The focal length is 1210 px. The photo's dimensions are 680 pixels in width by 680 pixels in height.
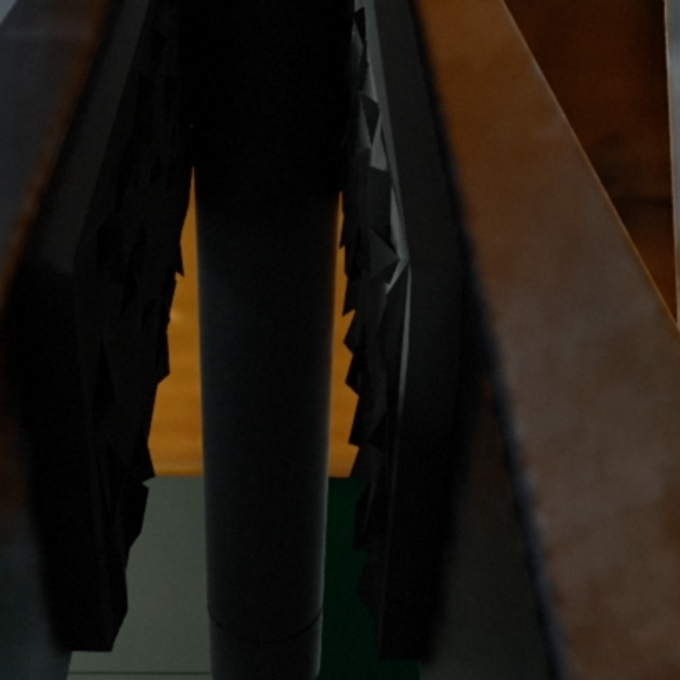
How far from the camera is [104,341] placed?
0.167 feet

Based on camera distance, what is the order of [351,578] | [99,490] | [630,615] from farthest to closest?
[351,578], [99,490], [630,615]

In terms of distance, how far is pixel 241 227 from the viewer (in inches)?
3.55

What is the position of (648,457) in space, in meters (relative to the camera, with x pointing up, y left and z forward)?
(-0.003, -0.009, 0.036)

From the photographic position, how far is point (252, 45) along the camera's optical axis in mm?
82

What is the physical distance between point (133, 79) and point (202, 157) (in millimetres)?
28

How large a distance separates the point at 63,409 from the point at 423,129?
0.021 metres

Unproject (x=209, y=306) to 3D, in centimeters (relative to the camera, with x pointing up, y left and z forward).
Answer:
(0.3, 1.0, 9.6)

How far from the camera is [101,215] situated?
50 millimetres

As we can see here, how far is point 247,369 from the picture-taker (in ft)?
0.321

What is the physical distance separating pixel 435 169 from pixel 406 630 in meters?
0.021

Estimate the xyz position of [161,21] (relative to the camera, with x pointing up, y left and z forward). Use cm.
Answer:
(1.9, 1.1, 7.0)

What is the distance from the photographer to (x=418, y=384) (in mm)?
47

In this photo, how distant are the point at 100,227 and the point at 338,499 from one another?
1.977 feet

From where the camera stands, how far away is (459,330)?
0.150 ft

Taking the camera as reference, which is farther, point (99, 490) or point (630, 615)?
point (99, 490)

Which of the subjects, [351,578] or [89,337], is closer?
[89,337]

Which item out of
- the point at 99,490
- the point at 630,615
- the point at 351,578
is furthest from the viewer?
the point at 351,578

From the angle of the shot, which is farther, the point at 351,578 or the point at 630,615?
the point at 351,578

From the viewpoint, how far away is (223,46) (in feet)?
0.271

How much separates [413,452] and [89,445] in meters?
0.013

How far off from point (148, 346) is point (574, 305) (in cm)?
3.0

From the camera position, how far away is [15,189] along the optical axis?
1.88 inches
